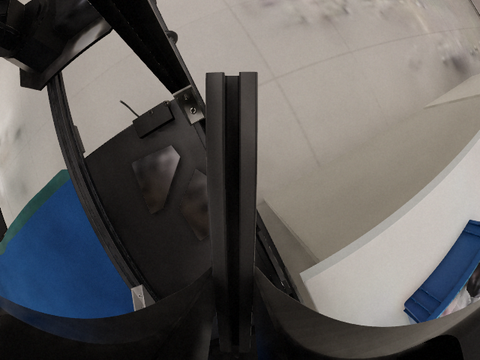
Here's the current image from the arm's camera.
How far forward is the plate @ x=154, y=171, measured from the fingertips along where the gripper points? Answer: 5.0 inches.
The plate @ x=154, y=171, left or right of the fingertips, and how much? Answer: Left: 3.6 inches.
